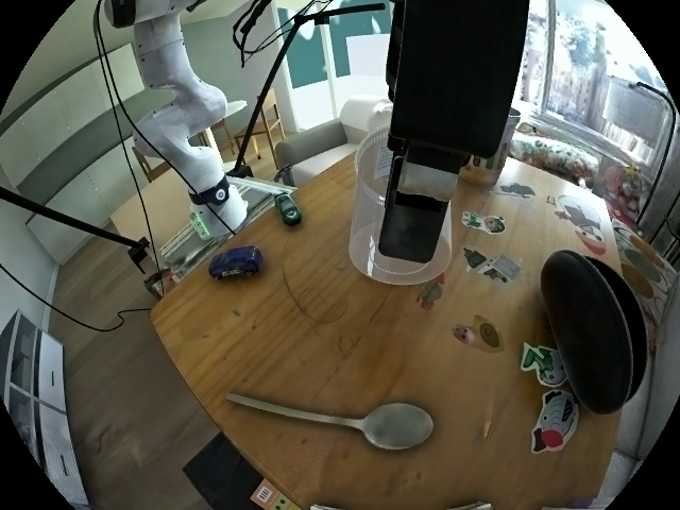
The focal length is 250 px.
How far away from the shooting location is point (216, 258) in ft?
0.89

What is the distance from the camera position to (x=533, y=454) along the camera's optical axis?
109 mm

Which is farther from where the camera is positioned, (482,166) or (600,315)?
(482,166)

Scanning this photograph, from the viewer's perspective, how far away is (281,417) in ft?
0.54

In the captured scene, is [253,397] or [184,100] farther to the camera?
[184,100]

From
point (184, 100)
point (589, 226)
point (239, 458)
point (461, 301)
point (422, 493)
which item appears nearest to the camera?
point (422, 493)

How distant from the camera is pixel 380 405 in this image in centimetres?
16.6

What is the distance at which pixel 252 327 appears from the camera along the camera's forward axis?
225 millimetres

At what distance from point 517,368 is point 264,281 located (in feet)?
0.86

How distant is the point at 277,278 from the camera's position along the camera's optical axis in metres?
0.26

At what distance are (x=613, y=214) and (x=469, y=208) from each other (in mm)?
1434

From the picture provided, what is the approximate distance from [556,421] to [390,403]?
14.8cm

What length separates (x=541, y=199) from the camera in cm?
30.9

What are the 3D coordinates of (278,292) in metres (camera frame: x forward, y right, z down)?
(0.250, -0.062, 0.038)

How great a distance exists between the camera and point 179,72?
0.36 meters

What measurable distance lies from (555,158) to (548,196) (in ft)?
3.42

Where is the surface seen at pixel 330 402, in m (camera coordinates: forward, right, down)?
(0.172, -0.007, 0.113)
